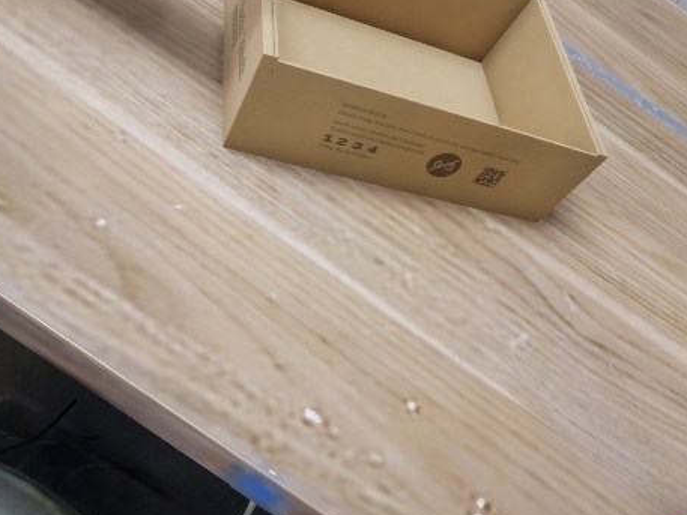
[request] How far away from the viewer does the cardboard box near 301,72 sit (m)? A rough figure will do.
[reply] 0.35 meters
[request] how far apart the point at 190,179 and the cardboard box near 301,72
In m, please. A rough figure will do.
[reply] 0.08 meters
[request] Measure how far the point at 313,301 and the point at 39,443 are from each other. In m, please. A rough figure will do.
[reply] 0.89 meters
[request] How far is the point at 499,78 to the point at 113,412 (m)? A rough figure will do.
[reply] 0.88 meters
